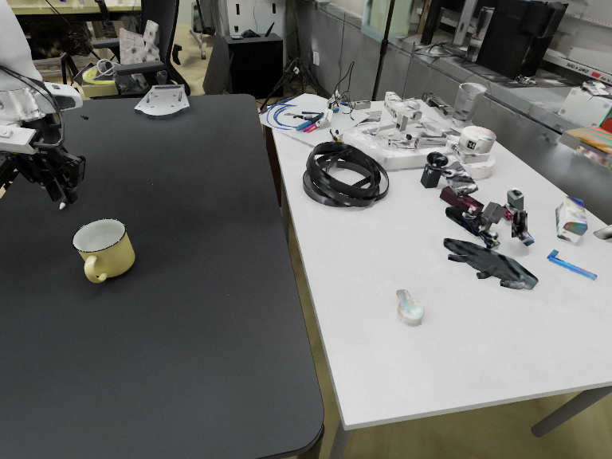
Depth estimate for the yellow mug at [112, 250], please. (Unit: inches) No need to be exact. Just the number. 26
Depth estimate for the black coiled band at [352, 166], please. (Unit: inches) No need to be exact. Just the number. 42
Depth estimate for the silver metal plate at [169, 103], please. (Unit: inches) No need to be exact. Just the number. 50
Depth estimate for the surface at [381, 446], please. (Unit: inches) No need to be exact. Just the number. 45
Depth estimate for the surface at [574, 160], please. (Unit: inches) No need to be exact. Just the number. 50
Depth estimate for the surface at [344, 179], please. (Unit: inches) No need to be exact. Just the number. 41
